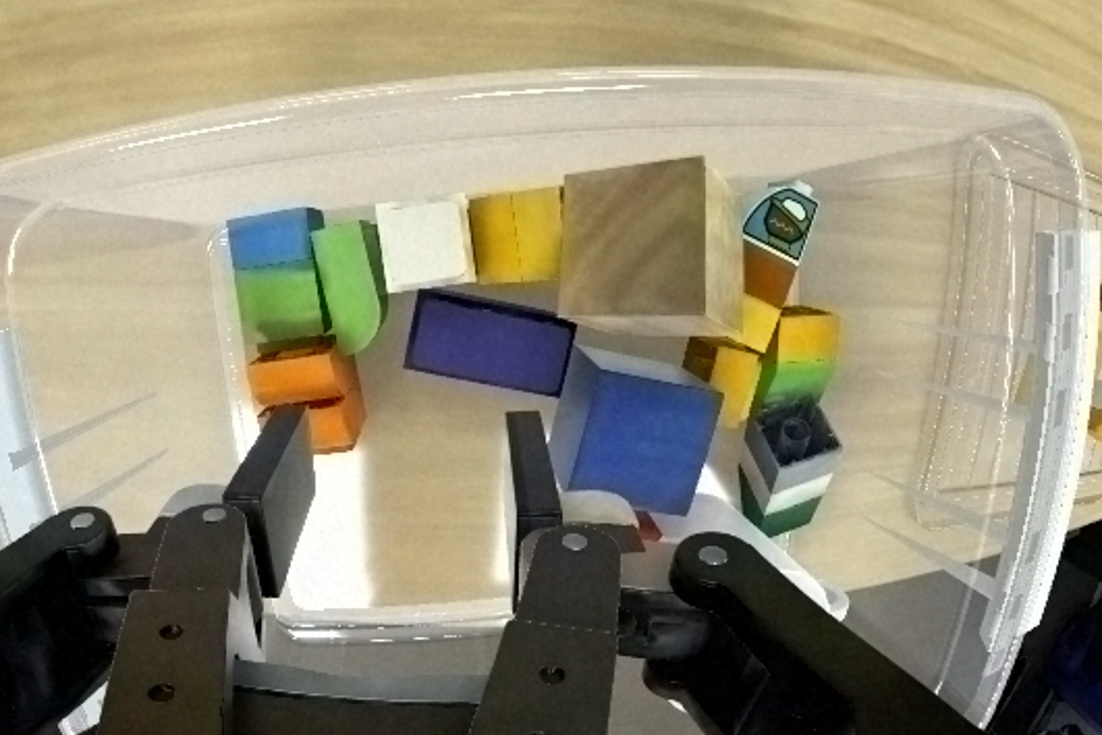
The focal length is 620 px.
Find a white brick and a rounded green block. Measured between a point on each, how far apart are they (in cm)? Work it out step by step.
White brick: pixel (432, 246), depth: about 21.4 cm
Rounded green block: pixel (368, 310), depth: about 22.7 cm
Gap in the image plane: about 3.3 cm
Depth gap = 22.7 - 21.4 = 1.3 cm
Straight-line distance = sqrt(gap in the image plane^2 + depth gap^2) = sqrt(3.3^2 + 1.3^2) = 3.5 cm
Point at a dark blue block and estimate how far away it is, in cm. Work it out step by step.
Position in the image: (540, 345)
Edge pixels: (411, 326), (570, 358)
Size in pixels = sqrt((570 - 411)^2 + (358 - 326)^2) = 162 px
Physical size: about 6.3 cm
Distance = focal length * physical size / size in pixels = 620 * 6.3 / 162 = 24.1 cm
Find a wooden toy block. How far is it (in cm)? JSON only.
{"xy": [690, 275], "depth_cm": 17.5}
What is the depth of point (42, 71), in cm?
24.5
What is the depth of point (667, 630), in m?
0.076
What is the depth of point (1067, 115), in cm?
25.5
